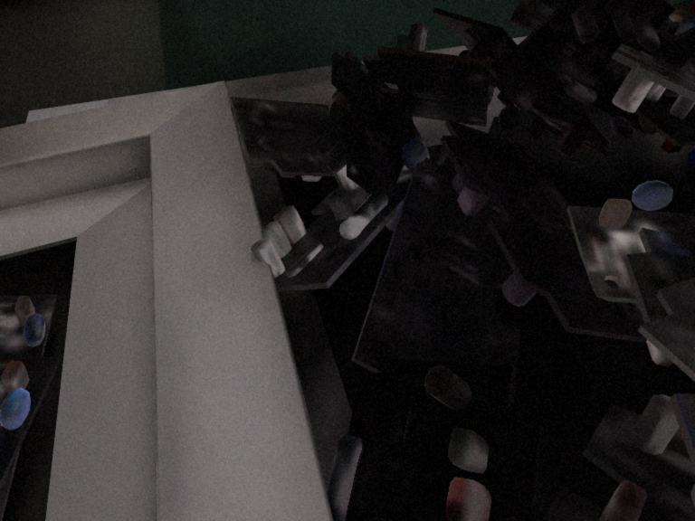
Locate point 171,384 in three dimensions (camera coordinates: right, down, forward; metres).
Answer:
(-0.039, 0.027, 0.134)

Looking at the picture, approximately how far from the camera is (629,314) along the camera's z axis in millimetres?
147

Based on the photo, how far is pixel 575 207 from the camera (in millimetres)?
168

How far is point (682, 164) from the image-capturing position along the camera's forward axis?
0.23 meters

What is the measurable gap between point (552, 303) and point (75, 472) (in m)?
0.12

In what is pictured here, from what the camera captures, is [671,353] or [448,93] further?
[448,93]

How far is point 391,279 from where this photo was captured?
14.6cm

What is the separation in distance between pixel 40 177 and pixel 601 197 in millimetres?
204

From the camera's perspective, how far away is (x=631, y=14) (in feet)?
0.61

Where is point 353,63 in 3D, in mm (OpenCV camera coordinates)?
(2, -71, 220)

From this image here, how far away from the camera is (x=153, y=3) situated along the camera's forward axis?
17.89 inches

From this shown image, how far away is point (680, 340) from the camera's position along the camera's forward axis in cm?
10.9

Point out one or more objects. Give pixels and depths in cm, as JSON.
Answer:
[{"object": "dark board", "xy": [546, 232], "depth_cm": 15.8}]

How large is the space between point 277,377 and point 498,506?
0.05 metres

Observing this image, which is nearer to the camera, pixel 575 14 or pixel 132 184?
pixel 575 14

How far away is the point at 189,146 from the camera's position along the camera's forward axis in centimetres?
20.9

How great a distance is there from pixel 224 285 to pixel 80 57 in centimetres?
29.7

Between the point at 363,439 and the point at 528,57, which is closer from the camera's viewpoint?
the point at 363,439
